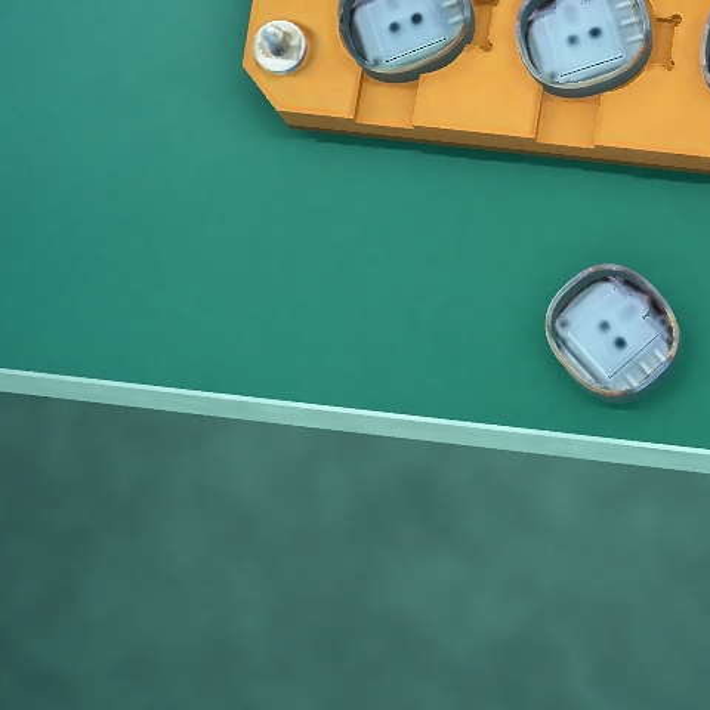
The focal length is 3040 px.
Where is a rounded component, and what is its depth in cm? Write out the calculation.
Position in the image: (607, 320)
Endpoints: (565, 284), (662, 381)
Span in the image = √((662 − 565)² + (381 − 284)²) = 137 px
Actual span ≈ 3.0 cm
Depth = focal length × actual span / span in the image = 3040 × 3.0 / 137 = 66.6 cm
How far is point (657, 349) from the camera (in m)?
0.655
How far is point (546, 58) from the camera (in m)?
0.660
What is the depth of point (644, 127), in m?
0.652
